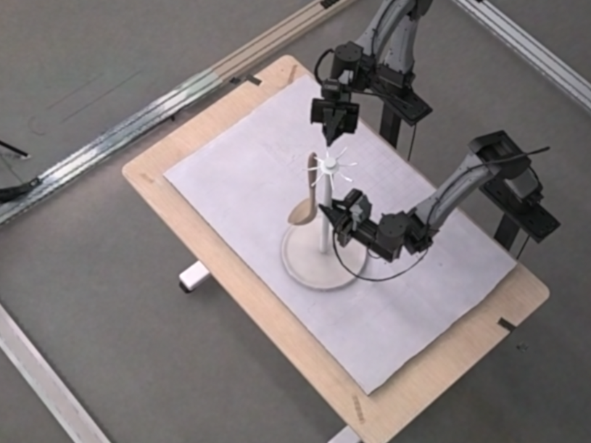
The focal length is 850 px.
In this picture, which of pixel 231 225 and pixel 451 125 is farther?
pixel 451 125

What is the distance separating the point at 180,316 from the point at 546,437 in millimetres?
1188

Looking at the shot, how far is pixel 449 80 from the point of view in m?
3.192

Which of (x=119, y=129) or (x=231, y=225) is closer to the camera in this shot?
(x=231, y=225)

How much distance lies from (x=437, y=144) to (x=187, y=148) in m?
1.100

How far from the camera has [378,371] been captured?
1.982m

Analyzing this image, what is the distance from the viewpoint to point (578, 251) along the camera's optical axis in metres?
2.852

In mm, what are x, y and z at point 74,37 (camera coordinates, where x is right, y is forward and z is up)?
(-857, 3295, 713)

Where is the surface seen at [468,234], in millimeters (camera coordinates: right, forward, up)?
(435, 2155, -33)

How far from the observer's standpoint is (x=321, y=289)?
6.815 ft

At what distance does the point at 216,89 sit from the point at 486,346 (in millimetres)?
1563

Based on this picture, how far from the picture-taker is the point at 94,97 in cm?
315.7

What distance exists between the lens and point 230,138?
2296mm

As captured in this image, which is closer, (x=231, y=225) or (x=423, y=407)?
(x=423, y=407)

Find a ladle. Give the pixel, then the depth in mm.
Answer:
(296, 217), 2026 mm

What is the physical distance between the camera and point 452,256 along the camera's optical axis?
2.125 meters

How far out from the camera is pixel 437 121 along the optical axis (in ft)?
10.181

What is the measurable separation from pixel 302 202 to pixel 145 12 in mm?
1642
